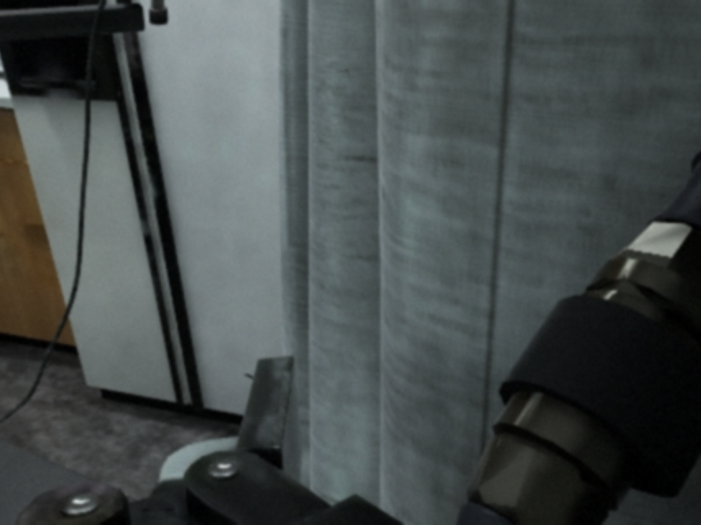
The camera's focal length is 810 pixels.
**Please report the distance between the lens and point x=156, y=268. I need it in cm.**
191.6 centimeters

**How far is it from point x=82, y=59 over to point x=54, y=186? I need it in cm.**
35.8 centimeters

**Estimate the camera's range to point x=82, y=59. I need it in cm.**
166.8 centimeters

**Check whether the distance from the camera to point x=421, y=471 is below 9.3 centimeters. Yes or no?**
no

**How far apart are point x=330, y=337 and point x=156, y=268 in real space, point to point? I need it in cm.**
156.9 centimeters

